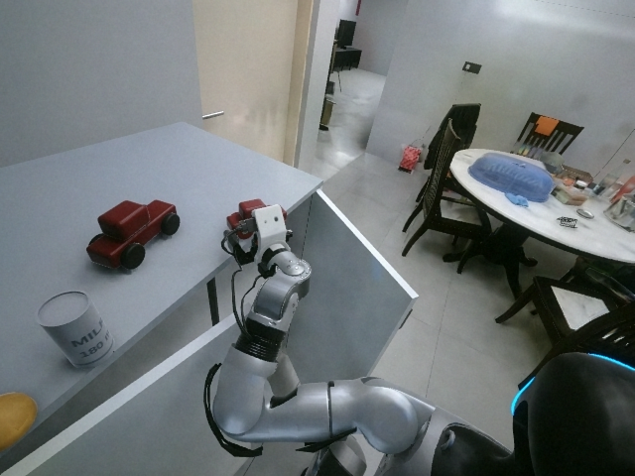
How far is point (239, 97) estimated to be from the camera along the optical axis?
1.41 m

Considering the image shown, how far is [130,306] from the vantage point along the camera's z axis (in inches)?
17.04

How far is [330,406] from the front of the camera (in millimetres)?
342

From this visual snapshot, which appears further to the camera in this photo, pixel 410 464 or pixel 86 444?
pixel 86 444

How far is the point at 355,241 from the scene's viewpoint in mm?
700

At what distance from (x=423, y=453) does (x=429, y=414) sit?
4.1 centimetres

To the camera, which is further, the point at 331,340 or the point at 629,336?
the point at 629,336

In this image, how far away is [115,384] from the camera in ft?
2.08

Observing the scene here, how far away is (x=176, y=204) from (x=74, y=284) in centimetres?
25.4

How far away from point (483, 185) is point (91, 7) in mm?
2012

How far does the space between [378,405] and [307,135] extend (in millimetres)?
1818

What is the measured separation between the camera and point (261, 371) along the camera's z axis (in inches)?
14.04

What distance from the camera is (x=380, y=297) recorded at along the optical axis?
65.6cm

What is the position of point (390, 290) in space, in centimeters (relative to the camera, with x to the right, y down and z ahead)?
(16.1, 11.5, 62.0)

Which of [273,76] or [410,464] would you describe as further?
[273,76]

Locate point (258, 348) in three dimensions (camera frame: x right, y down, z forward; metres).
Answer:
(-0.077, 0.144, 0.364)

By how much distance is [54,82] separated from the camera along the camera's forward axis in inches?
26.11
